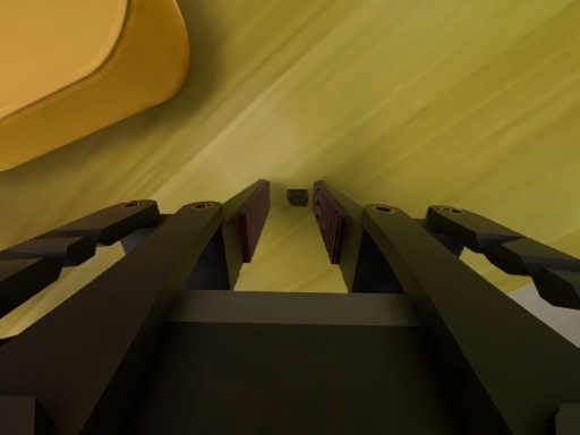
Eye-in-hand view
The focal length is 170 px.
What move in the plane normal to the approach direction makes the tool tip face pixel (52, 67) head-on in inches? Just the number. Positive means left and down.

[7, -3]

left shift needed to align gripper with pixel (171, 59)?

yep

Operator question: is pixel (150, 101) on the right of the gripper?

nope

Going 1.9 inches along the direction the fingers point: short of pixel (52, 67) still?

nope

Could you estimate how far the black key cap at (296, 195) is from the camera in inches? Just the number.

6

